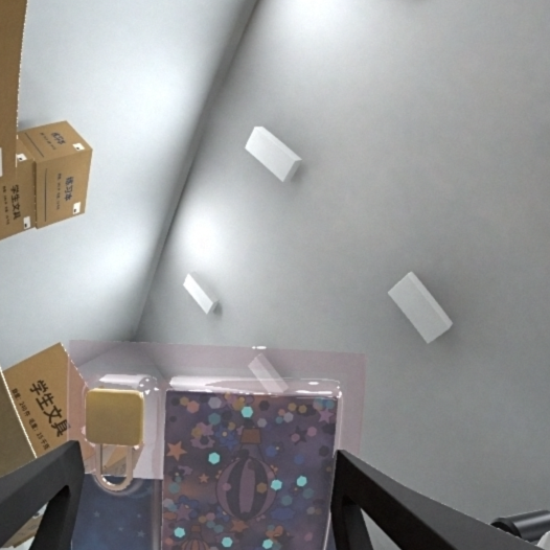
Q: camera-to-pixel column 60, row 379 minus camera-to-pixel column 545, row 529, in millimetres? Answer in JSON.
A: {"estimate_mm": 860}
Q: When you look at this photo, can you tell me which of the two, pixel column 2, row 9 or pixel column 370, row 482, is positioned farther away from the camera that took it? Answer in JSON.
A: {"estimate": "pixel column 2, row 9"}
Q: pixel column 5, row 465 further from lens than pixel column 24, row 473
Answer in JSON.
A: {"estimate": true}
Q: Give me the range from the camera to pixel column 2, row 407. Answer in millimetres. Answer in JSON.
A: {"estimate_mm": 247}
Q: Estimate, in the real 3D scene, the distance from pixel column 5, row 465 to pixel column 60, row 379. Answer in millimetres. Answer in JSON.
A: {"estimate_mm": 829}
